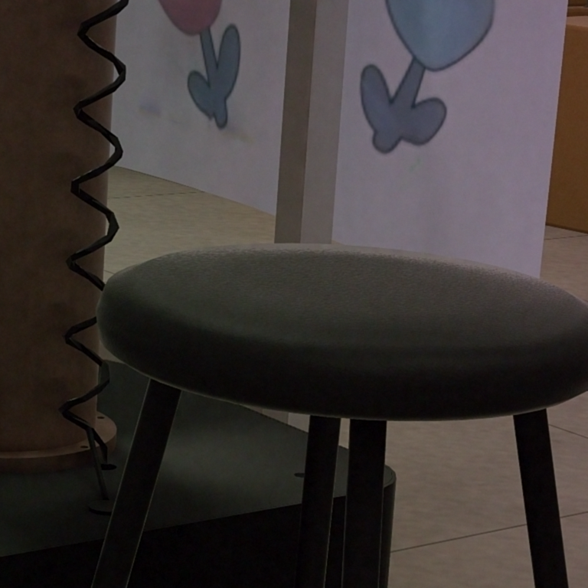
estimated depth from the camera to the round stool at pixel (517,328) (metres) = 1.4
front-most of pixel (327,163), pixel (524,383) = pixel (524,383)
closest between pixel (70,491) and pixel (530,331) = pixel (530,331)
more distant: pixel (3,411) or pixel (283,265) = pixel (3,411)
